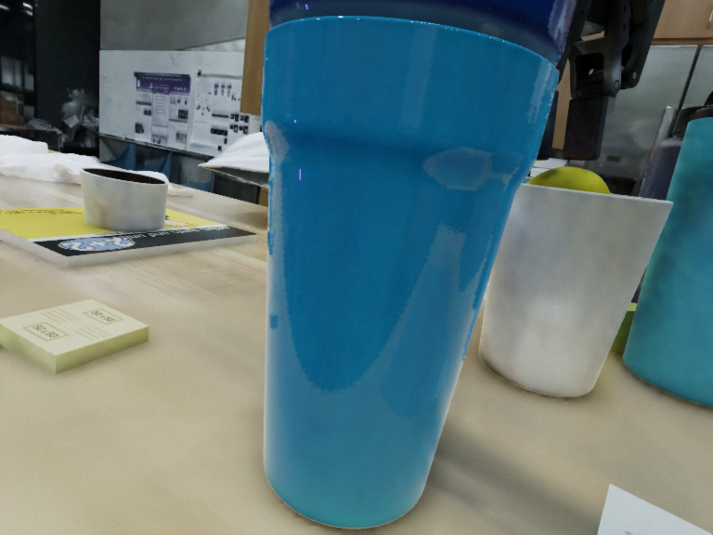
Which one is more distant from the lens: the yellow book seen at [85, 247] or the tall white cup seen at [555, 276]? Reply in plain English.
Answer: Looks like the yellow book.
What is the depth separation between the blue plastic tumbler seen at [368, 212] and point [236, 306], the farther of the two? Report lengths in inches. No need to be exact. Reply in plain English.
Answer: My estimate is 8 in.
Need the farther of point [209, 380] and the low white cup seen at [125, 192] from the camera. Reply in plain English.
Answer: The low white cup seen at [125, 192], it's more distant.
Need depth of point [134, 293] from the camera. Report lengths in inches. No need to be exact. Reply in plain English.
Answer: Close to 12 in.
Check whether the distance from the camera to point [135, 326] is below 7 in.
Answer: No
what depth is point [123, 452] at
Report lengths in inches. No need to be exact. Reply in plain English.
Answer: It's about 6 in away.
i need the depth for point [592, 87]
Report lengths in inches. No need to be exact. Reply in plain English.
Answer: I'd say 10 in.
What's the length of the vector from the blue plastic tumbler seen at [368, 212] to point [236, 306]? Report lengths in inches. No need to be exact. Reply in plain English.
Answer: Estimated: 9 in.
